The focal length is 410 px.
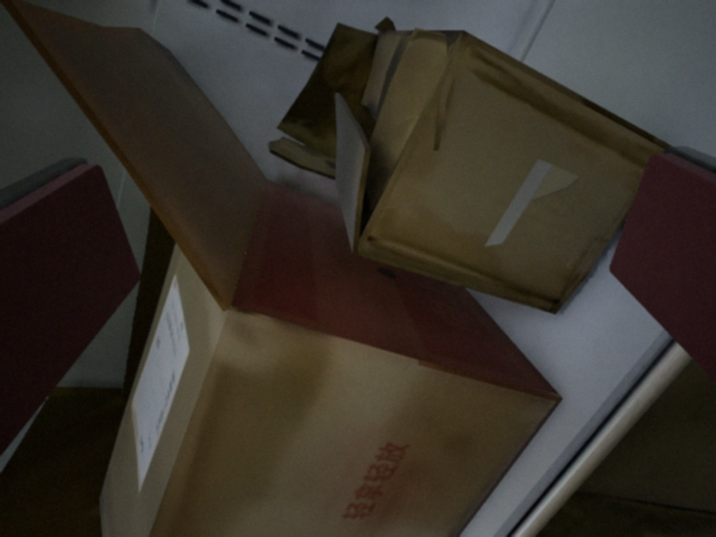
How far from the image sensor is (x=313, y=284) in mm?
234

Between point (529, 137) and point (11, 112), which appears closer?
point (529, 137)

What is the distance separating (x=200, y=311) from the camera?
0.21m

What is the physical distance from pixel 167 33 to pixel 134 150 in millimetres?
245

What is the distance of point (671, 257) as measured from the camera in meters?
0.06

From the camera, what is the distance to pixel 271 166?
408mm

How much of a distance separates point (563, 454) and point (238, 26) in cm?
39.7

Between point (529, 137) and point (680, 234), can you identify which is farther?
point (529, 137)

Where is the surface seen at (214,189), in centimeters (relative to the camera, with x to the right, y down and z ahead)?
(-8.6, -4.7, 24.5)

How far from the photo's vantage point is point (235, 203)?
10.54 inches

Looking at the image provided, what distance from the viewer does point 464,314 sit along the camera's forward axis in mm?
291

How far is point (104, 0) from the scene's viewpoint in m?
0.33

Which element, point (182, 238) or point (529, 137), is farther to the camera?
point (529, 137)

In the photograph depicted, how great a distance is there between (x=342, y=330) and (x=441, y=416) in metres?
0.08

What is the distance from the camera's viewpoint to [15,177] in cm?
37.7

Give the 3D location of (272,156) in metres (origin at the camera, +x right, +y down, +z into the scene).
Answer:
(-0.084, -0.110, 0.403)

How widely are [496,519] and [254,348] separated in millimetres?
191
